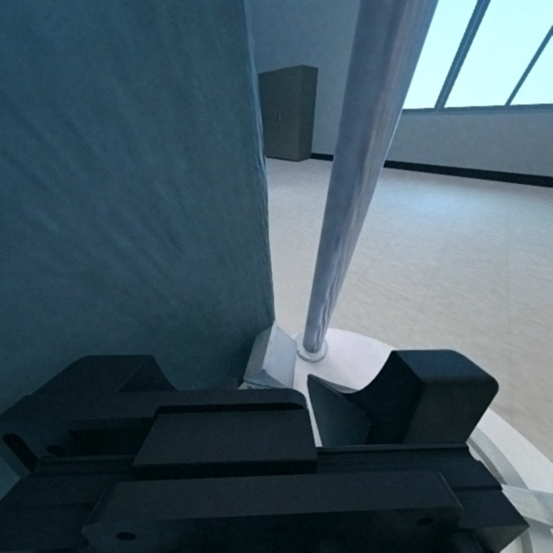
[INFO] the surface at x=224, y=371 left-right relation to gripper: Left.
[INFO] the surface at x=266, y=289 z distance from camera: 6.1 in.
[INFO] the surface at x=249, y=346 offset from gripper (L/R): Left by 0.9 in.
[INFO] fingertips to the surface at x=224, y=371 along approach axis: 0.6 in.
[INFO] lateral and vertical gripper move to the surface at x=266, y=289: Left by 0.2 in, up by 2.5 in.
